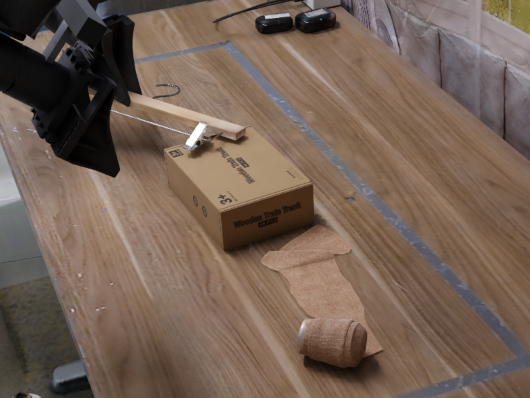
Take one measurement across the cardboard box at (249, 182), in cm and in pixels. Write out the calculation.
True size ≈ 17.7 cm
Edge pixels: (183, 203), (297, 168)
Size in the image = √((297 − 183)² + (203 − 168)²) = 119 px
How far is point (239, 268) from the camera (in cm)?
148.9
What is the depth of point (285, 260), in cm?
149.3
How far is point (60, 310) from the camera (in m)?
2.861
